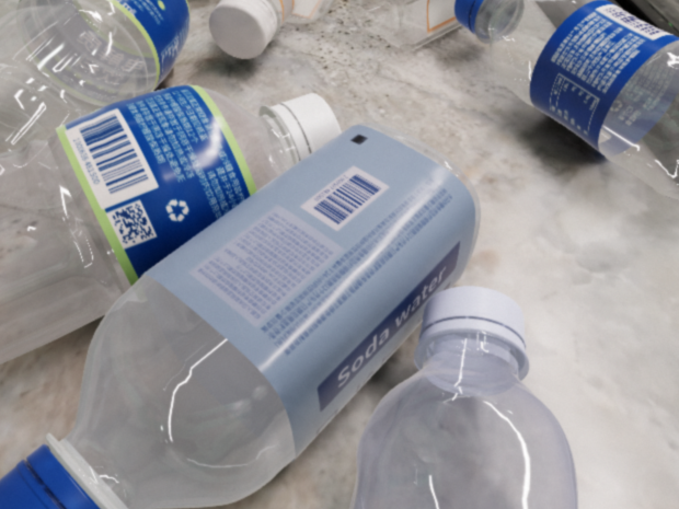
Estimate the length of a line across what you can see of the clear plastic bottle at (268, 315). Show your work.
Real span ~ 12.6 cm
Endpoints: (89, 495), (435, 149)
Span in pixels = sqrt((435 - 89)**2 + (495 - 149)**2) = 489 px
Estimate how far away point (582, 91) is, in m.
0.245
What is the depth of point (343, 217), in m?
0.163
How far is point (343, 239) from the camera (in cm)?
15.8
